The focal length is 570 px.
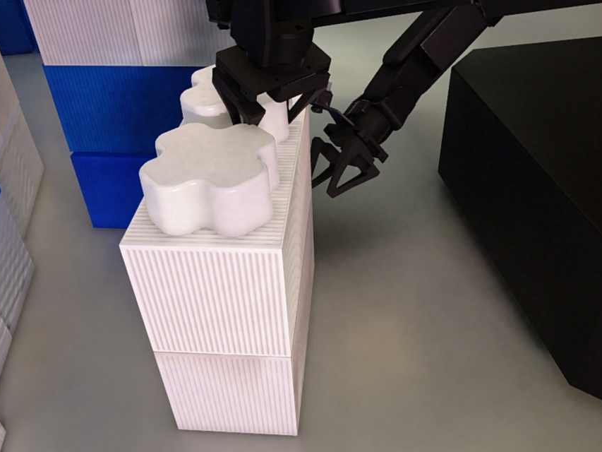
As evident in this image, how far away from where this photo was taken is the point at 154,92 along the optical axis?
85.2 cm

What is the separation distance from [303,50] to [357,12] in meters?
0.108

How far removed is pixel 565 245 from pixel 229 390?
0.426 meters

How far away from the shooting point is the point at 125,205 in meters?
0.981

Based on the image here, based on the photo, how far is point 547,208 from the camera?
69.3 centimetres

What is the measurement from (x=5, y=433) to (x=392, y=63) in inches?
28.44

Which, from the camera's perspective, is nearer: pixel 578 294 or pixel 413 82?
pixel 578 294

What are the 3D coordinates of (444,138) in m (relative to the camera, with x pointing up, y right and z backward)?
(0.156, 0.256, -1.009)

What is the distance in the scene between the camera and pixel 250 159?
0.519m

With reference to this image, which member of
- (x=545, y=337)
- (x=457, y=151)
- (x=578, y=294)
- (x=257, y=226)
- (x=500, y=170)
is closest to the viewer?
(x=257, y=226)

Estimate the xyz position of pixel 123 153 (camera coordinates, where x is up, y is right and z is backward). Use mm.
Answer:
(118, -289, -927)

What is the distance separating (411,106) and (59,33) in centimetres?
51.7

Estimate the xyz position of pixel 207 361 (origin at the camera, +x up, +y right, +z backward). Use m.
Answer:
(-0.145, -0.101, -0.609)

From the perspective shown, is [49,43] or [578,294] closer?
[578,294]

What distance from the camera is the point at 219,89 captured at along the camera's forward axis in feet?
1.868

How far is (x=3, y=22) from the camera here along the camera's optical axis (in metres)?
1.619

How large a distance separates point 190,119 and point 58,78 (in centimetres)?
35.1

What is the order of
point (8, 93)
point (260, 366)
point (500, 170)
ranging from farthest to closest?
1. point (8, 93)
2. point (500, 170)
3. point (260, 366)

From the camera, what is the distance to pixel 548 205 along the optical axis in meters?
0.688

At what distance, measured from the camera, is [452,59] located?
33.65 inches

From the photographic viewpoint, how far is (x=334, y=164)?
88.9 centimetres

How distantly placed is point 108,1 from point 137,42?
63 mm

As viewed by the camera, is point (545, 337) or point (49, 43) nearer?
point (545, 337)
